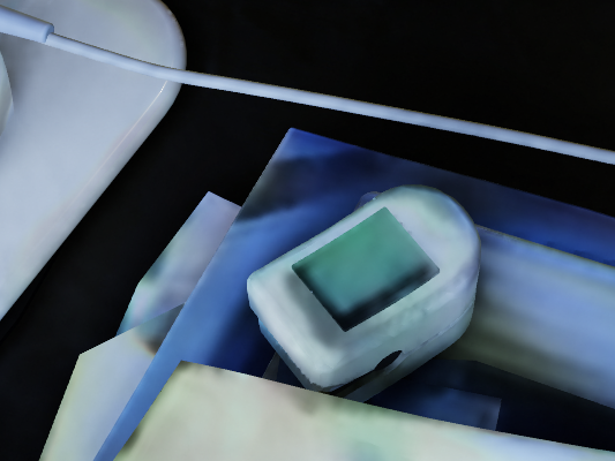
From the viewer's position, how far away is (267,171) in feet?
1.583

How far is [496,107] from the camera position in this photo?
0.544 m

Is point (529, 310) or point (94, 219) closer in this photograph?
point (529, 310)

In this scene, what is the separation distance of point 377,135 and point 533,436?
0.492 feet

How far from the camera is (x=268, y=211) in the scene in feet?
1.558

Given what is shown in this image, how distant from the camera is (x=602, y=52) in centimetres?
55.1

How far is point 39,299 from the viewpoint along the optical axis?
0.522 m

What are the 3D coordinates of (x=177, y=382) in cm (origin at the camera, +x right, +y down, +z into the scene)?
(-3.3, 3.9, 42.5)

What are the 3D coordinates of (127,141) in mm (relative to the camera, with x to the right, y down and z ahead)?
(-59, -29, 541)

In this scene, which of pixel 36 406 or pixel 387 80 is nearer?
pixel 36 406

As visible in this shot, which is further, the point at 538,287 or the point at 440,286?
the point at 538,287

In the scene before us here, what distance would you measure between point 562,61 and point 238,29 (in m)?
0.112

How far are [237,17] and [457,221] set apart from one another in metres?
0.180

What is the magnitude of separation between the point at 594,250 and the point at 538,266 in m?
0.018

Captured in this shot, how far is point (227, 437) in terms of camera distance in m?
0.414

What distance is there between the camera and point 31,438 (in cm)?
49.6

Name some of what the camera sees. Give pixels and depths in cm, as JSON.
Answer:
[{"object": "small light pulse oximeter", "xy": [373, 280], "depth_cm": 41.7}]

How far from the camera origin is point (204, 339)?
45.4 centimetres
